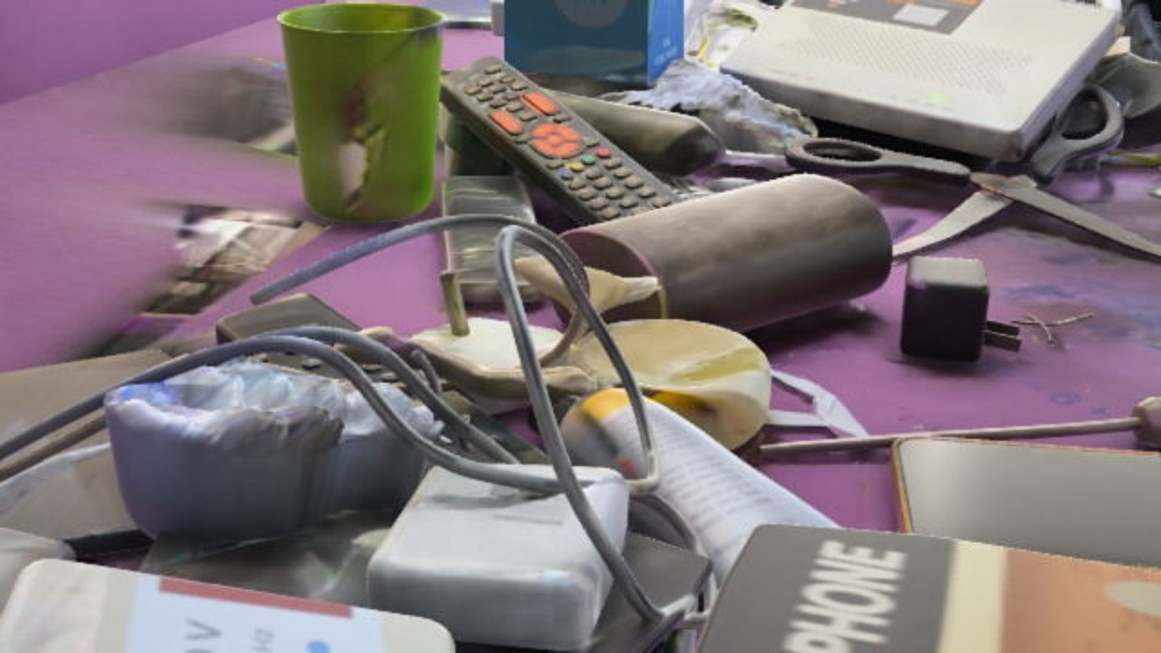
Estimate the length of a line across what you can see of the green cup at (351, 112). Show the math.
Real size ~ 6.6 cm
Endpoints: (292, 112), (438, 112)
Apparent size = 438 - 292 = 146 px
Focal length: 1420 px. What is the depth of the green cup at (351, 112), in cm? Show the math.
Depth = focal length * real size / apparent size = 1420 * 6.6 / 146 = 64.2 cm
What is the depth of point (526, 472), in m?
0.329
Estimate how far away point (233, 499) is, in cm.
32.7
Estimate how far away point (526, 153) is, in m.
0.655
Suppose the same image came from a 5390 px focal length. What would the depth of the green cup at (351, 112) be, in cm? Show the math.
Depth = focal length * real size / apparent size = 5390 * 6.6 / 146 = 243.7 cm
